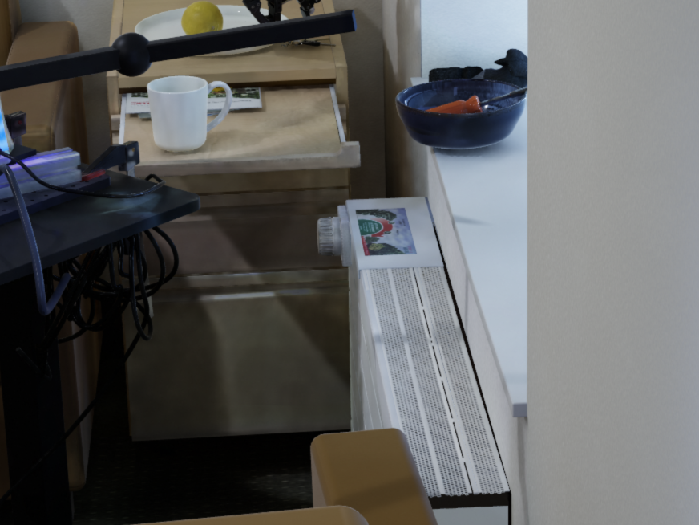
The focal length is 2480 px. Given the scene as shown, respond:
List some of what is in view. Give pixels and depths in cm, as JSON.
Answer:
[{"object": "black cord", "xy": [120, 196], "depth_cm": 336.2}, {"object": "white mug", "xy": [175, 112], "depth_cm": 371.9}]

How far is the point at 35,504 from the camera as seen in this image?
368.8cm

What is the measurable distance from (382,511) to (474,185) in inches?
32.43

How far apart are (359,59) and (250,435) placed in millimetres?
743

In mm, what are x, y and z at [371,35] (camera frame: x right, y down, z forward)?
(41, -424, 4636)

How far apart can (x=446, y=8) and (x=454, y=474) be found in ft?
3.630

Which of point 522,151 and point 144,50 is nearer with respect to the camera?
point 144,50

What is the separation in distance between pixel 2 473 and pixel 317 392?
1.800 feet

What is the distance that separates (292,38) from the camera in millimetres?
2646

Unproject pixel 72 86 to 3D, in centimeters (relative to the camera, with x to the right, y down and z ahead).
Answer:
(-48.2, -30.6, 431.3)

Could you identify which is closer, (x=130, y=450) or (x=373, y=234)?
(x=373, y=234)

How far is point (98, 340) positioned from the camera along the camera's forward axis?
15.082 feet

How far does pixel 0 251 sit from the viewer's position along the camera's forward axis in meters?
3.247

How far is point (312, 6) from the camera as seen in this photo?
4.110 m

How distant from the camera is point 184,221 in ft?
13.438

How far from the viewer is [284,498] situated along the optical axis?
4215mm

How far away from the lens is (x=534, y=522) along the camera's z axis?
2635 mm
